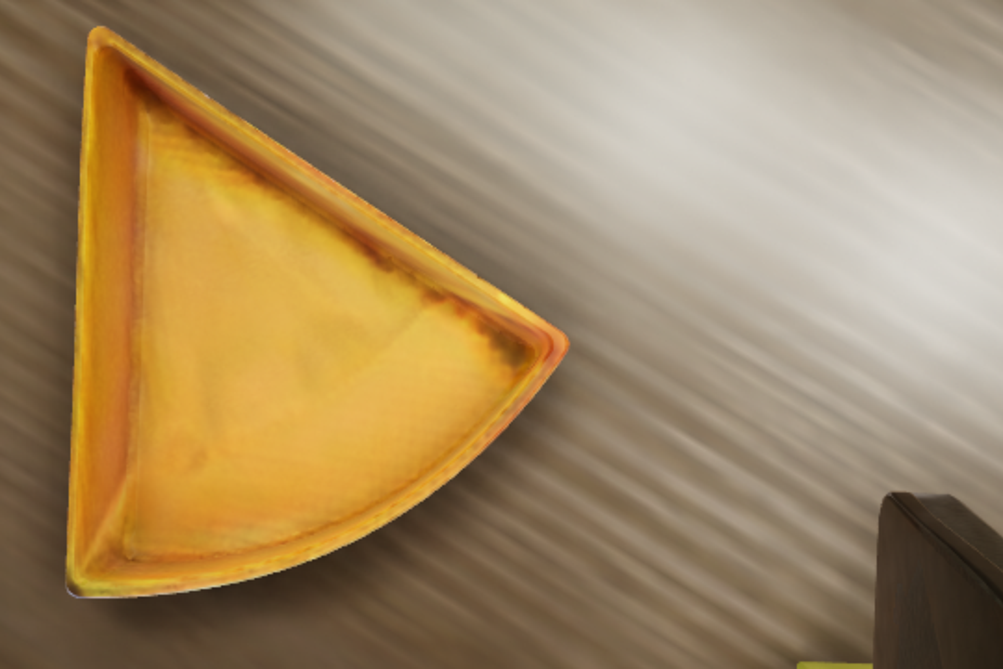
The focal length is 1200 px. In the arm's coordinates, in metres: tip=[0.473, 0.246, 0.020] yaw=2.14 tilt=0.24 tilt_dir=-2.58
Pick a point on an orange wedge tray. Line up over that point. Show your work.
Orange wedge tray: at (335, 398)
Spot straight below the gripper: (483, 540)
Offset right in the image ≈ -0.019 m
Offset up in the image ≈ 0.019 m
Image right, in the arm's axes = (cos(yaw), sin(yaw)) = (cos(2.14), sin(2.14)) = (-0.539, 0.842)
Image up, in the arm's axes = (-sin(yaw), cos(yaw)) = (-0.842, -0.539)
Move = offset right · image right + offset up · image up = -0.019 · (-0.539, 0.842) + 0.019 · (-0.842, -0.539) = (-0.006, -0.026) m
New position = tip + move = (0.473, 0.246) + (-0.006, -0.026) = (0.467, 0.220) m
Distance to move = √((-0.006)² + (-0.026)²) = 0.027 m
Already lined up (within 0.02 m)? 0.027 ≥ 0.02, so no
